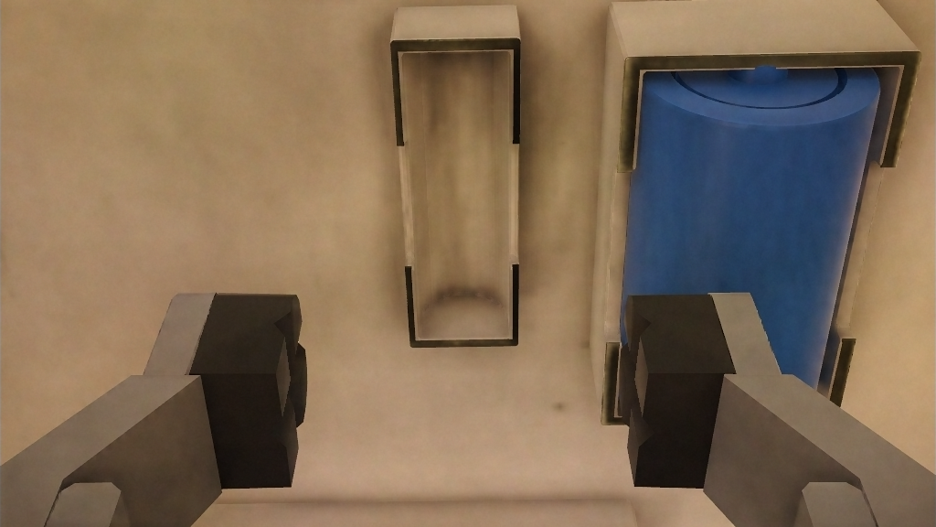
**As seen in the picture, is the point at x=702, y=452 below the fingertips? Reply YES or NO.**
YES

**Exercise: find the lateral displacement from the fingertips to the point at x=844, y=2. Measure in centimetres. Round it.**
right 6

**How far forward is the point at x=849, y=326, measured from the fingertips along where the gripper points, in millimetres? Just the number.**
27

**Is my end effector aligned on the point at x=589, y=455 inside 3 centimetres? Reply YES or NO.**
NO

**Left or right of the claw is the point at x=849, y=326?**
right

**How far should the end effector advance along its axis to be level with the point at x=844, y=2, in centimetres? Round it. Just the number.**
4

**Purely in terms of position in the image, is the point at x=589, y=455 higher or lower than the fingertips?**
lower

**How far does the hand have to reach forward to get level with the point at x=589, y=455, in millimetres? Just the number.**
44

